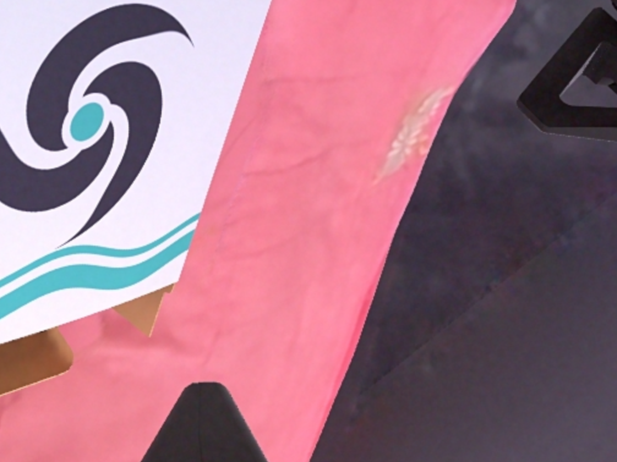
estimated depth of the spot at (516, 326) ... 76.0 cm.
depth order the spot at (76, 265) vs the spot at (561, 436) - farther ... The spot at (561, 436).
the spot at (126, 174) depth estimate ... 29.1 cm.
viewer distance to the spot at (493, 81) ... 67.6 cm.
the spot at (493, 81) ↔ the spot at (76, 265) distance ... 44.6 cm.
